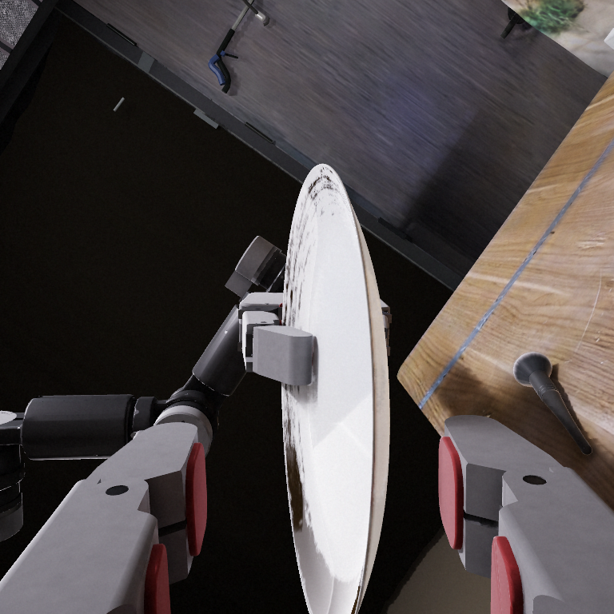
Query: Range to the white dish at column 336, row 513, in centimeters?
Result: 32.7 centimeters
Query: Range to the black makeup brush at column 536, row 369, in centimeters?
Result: 54.1 centimeters
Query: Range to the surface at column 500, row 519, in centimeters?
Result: 13.4 centimeters
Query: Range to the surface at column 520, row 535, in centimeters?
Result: 12.4 centimeters
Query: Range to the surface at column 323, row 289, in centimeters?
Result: 36.8 centimeters
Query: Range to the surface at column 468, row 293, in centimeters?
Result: 93.8 centimeters
